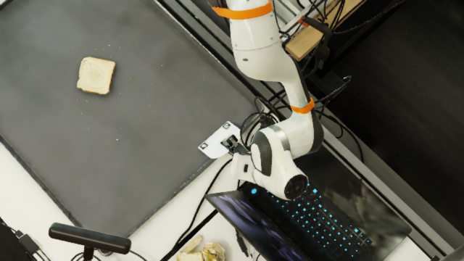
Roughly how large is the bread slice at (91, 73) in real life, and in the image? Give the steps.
Physical size ≈ 10.1 cm
Endpoints: (88, 92), (94, 60)
Size in the image = √((94 - 88)² + (92 - 60)²) = 33 px
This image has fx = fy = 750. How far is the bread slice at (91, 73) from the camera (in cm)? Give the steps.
Distance = focal length · physical size / size in the image = 750 · 10.1 / 33 = 229.5 cm
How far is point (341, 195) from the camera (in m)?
2.034
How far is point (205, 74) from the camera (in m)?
2.188
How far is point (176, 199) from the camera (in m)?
2.072
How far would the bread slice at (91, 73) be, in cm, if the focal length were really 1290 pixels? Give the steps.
Distance = focal length · physical size / size in the image = 1290 · 10.1 / 33 = 394.8 cm
